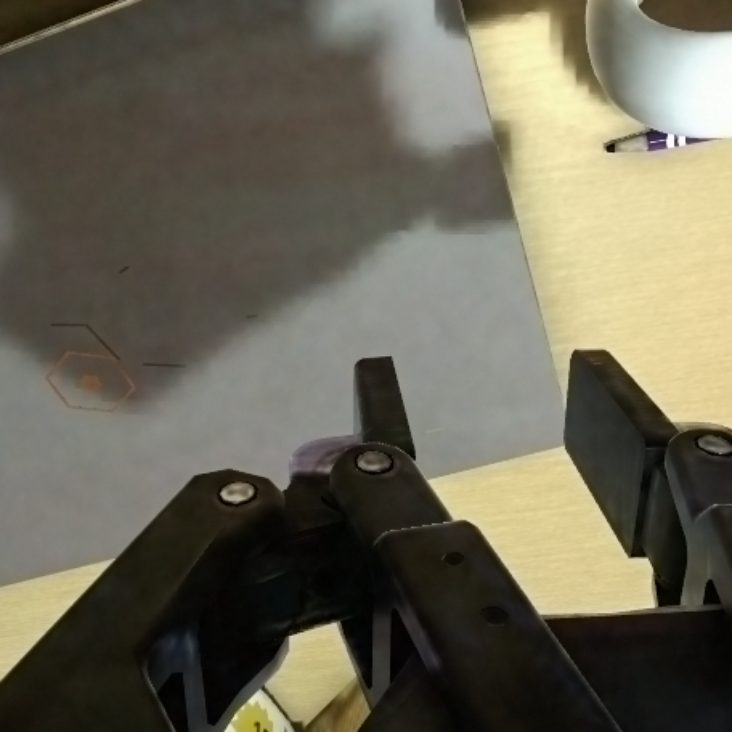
Which is farther out, pixel (x=317, y=447) or pixel (x=37, y=589)?
pixel (x=37, y=589)

Say the depth of pixel (x=219, y=153). Answer in centimeters. Roughly is fine. Write numbers in words.
twenty-eight centimetres

Camera-to-pixel (x=490, y=614) range? Answer in centimeters. Roughly is fine. Write numbers in words.
nine centimetres

